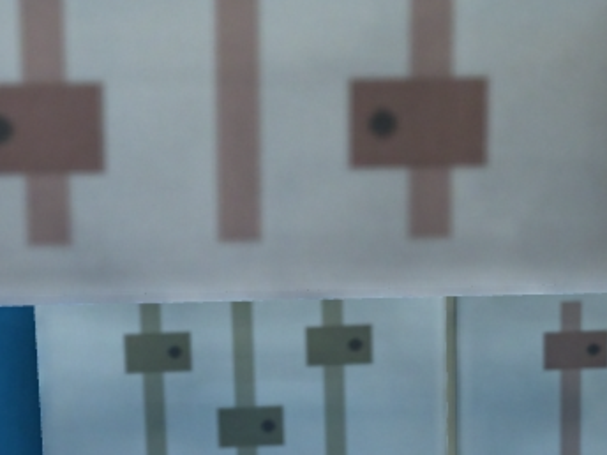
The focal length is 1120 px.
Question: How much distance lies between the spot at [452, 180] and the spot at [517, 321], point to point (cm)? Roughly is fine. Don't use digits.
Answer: Eleven centimetres.

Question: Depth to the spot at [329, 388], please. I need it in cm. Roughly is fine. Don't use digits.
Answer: Nineteen centimetres.

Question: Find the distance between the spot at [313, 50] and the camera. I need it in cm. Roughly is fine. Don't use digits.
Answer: Eight centimetres.

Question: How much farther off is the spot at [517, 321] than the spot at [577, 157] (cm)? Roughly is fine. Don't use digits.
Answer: Eleven centimetres.

